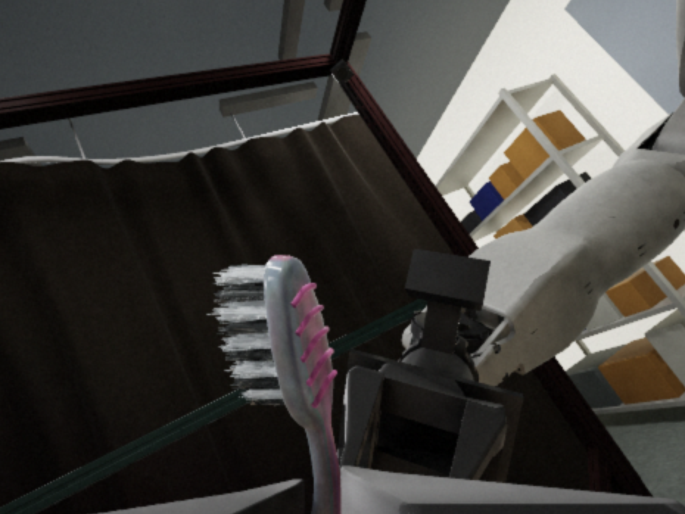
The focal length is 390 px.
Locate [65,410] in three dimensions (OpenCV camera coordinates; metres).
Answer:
(-0.779, 0.431, 1.094)

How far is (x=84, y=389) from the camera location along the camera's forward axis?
3.629 feet

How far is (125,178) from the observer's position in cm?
156.3

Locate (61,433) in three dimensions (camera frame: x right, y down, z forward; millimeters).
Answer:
(-761, 478, 1052)

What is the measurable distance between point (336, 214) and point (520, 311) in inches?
59.48

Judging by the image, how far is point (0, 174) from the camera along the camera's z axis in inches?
51.79

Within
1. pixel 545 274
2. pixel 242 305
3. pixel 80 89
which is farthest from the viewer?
pixel 80 89

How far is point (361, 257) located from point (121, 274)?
926 mm

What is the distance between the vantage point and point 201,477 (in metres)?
1.158

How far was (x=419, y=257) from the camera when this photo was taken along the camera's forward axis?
0.736 feet

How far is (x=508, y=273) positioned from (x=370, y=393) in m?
0.207

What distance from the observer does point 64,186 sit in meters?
1.416

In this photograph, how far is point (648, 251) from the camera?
385mm

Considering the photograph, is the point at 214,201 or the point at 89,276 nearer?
the point at 89,276

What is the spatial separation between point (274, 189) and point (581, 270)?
155.4 cm

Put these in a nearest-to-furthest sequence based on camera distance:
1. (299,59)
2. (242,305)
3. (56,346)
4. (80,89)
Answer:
1. (242,305)
2. (56,346)
3. (80,89)
4. (299,59)

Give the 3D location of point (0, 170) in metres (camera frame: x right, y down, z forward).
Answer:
(-1.155, -0.294, 1.321)

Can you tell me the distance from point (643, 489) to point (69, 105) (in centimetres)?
206.6

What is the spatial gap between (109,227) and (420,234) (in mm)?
1311

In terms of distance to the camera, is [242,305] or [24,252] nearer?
[242,305]

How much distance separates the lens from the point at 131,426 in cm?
113.2

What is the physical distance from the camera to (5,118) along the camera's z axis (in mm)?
1158

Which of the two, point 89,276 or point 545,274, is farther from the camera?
point 89,276
